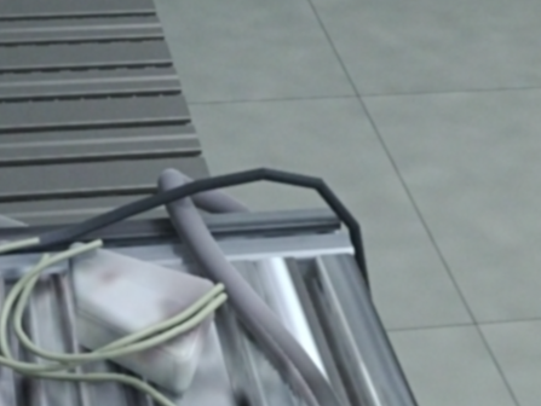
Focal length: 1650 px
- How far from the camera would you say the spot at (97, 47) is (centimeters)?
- around 110 cm
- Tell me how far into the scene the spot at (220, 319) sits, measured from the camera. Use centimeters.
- around 68 cm
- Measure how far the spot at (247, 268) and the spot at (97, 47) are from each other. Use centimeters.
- around 44 cm
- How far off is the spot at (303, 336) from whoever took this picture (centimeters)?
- around 65 cm
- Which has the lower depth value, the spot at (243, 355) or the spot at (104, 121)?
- the spot at (243, 355)
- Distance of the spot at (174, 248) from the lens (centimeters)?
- around 70 cm
